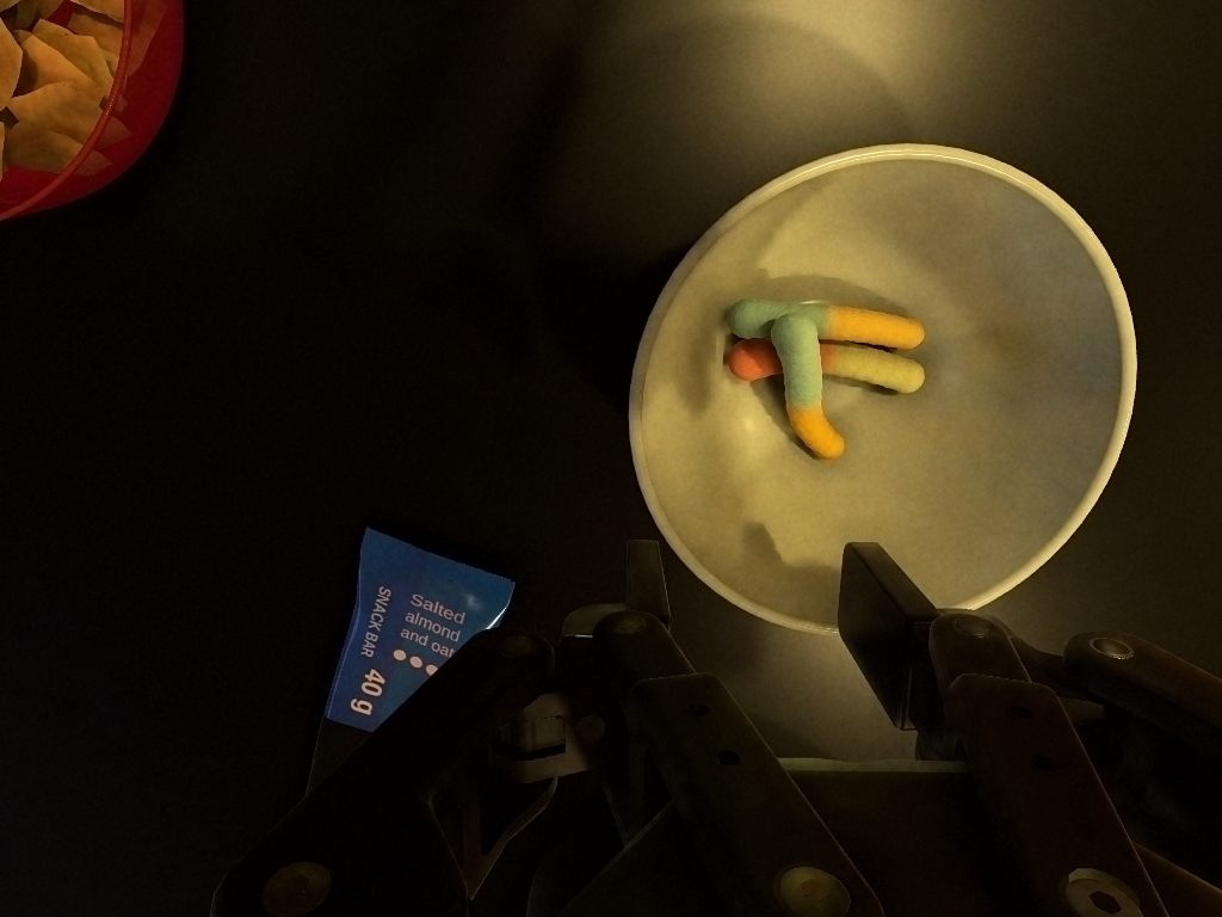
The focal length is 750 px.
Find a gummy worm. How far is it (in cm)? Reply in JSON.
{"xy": [847, 321], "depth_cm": 20.2}
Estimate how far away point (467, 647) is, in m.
0.114
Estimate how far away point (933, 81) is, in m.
0.210
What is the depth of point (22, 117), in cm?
18.6
